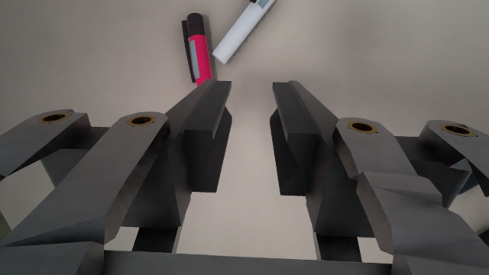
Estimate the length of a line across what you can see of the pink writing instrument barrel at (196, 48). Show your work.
True span ≈ 1.5 cm
Endpoints: (185, 50), (207, 47)
Span in pixels = √((207 − 185)² + (50 − 47)²) = 22 px
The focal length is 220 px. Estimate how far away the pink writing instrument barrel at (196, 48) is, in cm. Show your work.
Depth = focal length × true span / span in pixels = 220 × 1.5 / 22 = 15.0 cm
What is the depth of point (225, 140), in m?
0.089
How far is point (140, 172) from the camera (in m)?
0.034
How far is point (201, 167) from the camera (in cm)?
6.2
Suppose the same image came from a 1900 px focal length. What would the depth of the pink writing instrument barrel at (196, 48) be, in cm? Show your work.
Depth = focal length × true span / span in pixels = 1900 × 1.5 / 22 = 129.5 cm
